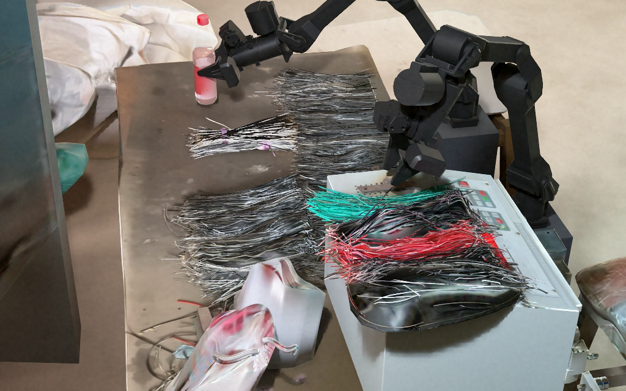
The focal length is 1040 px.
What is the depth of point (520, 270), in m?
1.631
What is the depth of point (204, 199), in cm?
216.5
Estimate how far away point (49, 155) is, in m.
2.419
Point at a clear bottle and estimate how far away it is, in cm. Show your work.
Location: (205, 84)
Opposite edges: (202, 25), (206, 105)
Size in pixels = sqrt((206 - 202)**2 + (105 - 25)**2) = 80 px
True size ~ 19.6 cm
Depth = focal length * true size / size in pixels = 1040 * 19.6 / 80 = 254.8 cm
